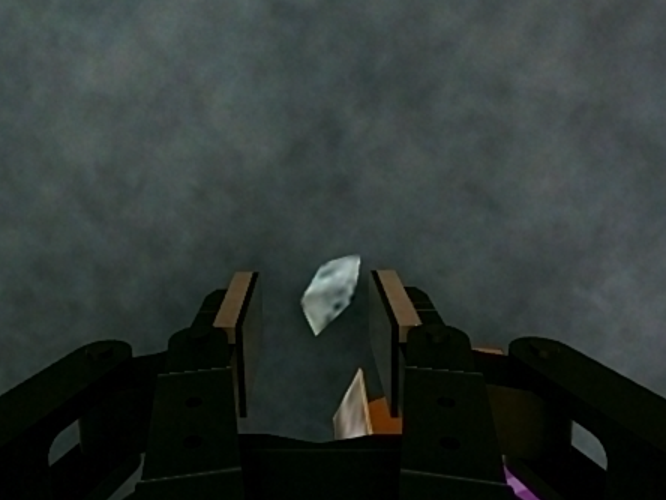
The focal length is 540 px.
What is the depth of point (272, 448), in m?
0.080
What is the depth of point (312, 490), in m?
0.070
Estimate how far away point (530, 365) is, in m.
0.096
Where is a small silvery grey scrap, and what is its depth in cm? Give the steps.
Pixel: (318, 302)
Edges: (306, 313), (359, 259)
Apparent size = √((359 - 306)² + (313 - 259)²) = 76 px
Actual size ≈ 2.2 cm
Depth = focal length × actual size / apparent size = 540 × 2.2 / 76 = 15.6 cm
